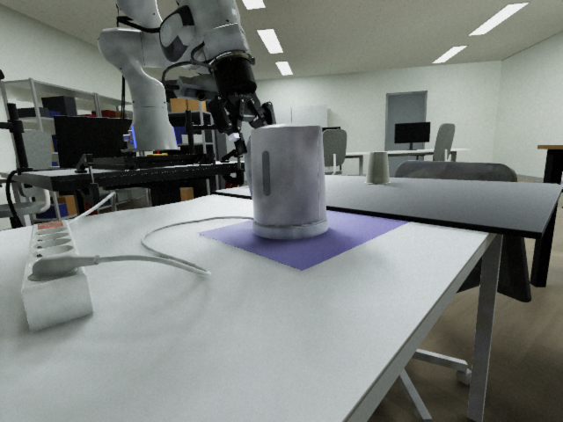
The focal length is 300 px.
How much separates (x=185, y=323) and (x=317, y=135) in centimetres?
33.1

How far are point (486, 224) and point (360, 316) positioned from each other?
13.78 inches

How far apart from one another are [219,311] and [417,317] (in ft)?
0.58

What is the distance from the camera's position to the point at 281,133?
0.46 meters

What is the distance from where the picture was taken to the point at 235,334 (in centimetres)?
24.7

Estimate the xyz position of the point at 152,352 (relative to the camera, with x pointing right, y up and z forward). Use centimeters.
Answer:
(-9.8, -10.8, 22.9)

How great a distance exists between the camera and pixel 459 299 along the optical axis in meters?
1.68

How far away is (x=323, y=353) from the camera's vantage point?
0.718ft

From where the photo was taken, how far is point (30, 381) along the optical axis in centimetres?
20.5

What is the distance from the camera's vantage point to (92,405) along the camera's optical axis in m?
0.18

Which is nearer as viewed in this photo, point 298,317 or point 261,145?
point 298,317

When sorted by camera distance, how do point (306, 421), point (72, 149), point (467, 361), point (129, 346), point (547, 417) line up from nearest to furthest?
point (306, 421)
point (129, 346)
point (547, 417)
point (467, 361)
point (72, 149)

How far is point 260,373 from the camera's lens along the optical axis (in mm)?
203

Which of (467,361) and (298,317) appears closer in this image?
(298,317)

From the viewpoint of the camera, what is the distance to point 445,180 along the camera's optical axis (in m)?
1.03

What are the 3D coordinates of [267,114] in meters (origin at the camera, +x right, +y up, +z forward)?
(-0.028, 0.200, 0.624)

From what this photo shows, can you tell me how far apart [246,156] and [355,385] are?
0.46 m
